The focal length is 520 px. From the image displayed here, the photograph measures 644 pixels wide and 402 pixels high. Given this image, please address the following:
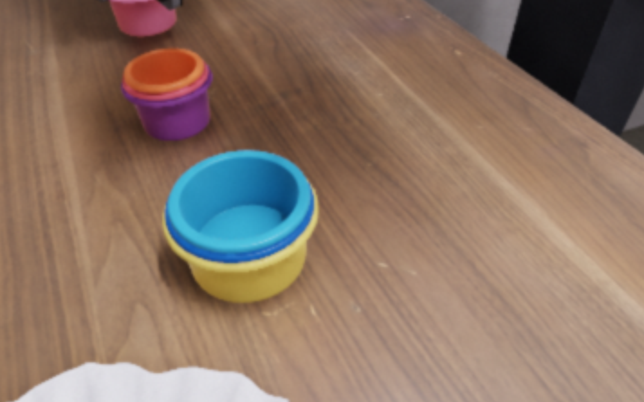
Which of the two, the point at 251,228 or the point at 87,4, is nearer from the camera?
the point at 251,228

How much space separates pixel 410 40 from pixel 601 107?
15.69 inches

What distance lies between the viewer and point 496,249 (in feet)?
1.070

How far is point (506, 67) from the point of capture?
48.0 cm

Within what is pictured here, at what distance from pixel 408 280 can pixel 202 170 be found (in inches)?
5.39

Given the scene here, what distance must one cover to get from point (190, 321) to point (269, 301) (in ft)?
0.150

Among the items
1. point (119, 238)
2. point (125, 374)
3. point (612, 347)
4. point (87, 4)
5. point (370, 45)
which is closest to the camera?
point (125, 374)

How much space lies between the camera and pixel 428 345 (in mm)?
279

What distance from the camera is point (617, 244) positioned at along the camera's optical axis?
0.329m

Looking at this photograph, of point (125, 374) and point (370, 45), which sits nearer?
point (125, 374)

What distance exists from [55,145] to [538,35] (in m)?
0.645

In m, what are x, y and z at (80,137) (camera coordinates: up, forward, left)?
(0.050, 0.412, 0.194)

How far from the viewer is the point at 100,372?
230 mm

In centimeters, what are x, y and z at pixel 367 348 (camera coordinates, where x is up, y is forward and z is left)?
(-7.9, 27.8, -2.4)

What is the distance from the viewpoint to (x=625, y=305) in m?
0.297

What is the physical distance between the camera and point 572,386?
0.862ft

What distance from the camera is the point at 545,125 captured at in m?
0.417
